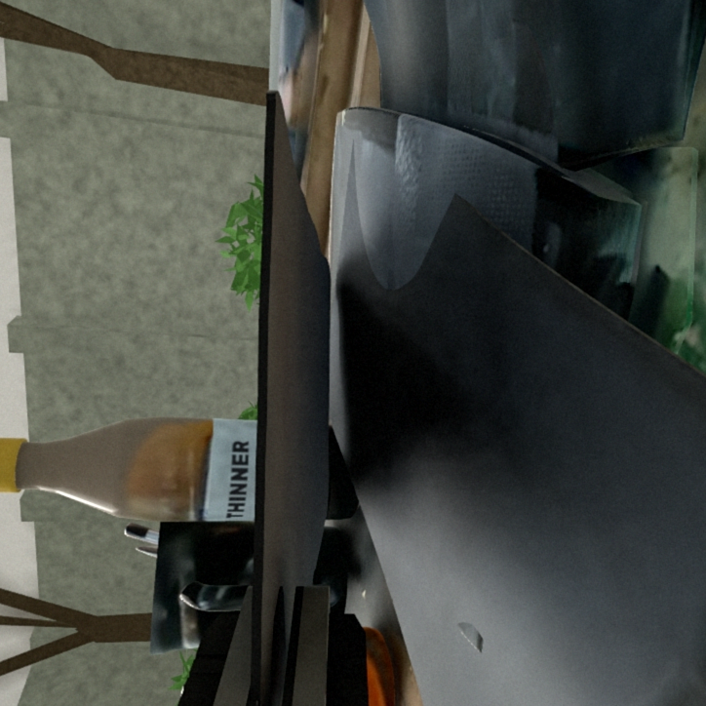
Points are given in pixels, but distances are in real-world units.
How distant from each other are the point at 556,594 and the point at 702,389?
0.06 meters

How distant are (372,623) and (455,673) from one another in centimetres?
14.3

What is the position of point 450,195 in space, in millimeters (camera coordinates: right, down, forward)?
(29, -46, 172)

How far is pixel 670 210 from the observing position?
14.6 centimetres

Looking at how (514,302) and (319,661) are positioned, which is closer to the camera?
(319,661)

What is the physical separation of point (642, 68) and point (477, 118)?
8.8cm

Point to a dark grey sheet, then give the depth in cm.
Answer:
[281,320], 11.2 cm

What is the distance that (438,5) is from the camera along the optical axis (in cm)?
21.4

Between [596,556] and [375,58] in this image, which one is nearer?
[596,556]

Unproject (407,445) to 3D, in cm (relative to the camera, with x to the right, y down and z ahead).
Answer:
(2.1, 3.6, 22.6)

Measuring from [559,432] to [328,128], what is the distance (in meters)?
0.30

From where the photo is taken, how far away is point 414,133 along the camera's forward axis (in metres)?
0.19

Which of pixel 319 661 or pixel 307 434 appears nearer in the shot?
pixel 319 661

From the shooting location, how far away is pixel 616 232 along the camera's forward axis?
137 mm

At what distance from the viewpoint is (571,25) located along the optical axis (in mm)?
143

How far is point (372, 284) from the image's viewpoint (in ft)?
0.82

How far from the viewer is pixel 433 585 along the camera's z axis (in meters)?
0.22

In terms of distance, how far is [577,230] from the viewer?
5.36 inches
